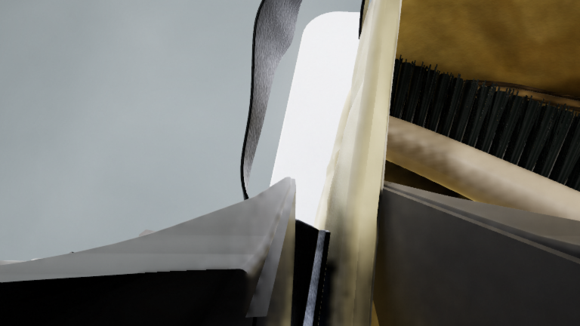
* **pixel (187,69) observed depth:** 1.33 m.
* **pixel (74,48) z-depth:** 1.45 m.
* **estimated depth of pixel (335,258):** 0.08 m.
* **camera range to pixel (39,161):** 1.23 m.
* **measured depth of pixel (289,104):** 0.34 m.
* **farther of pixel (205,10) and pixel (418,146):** Pixel (205,10).
